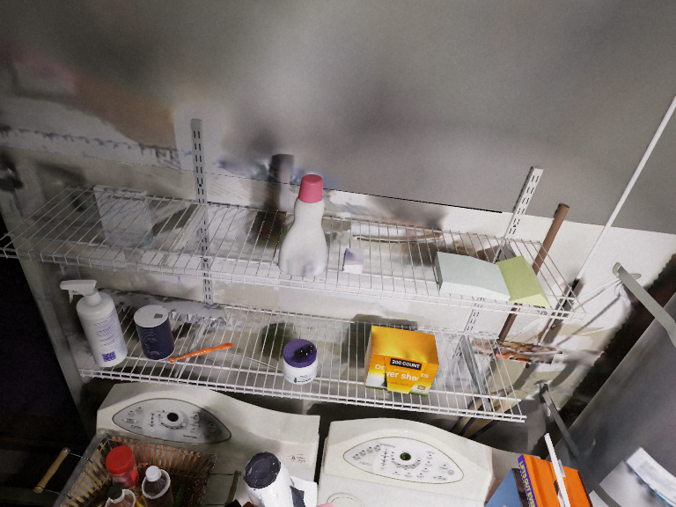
The orange fabric softener box at (396,355) or the pale grey block at (480,276): which one is nearer the camera?

pale grey block

I want to know how far the light green block at (511,271) is from the camera. Use cm. Number only.

102.7

Is the slatted basket at (40,485) further back in the scene than the spot at (633,250)? True or false?

False

How far is the spot at (122,354) beyond the spot at (237,78) as seen from the camera, in cm? Number only.

15.7

What's the z-distance of the spot at (346,341) from the camera, in cm? Number only.

149.1

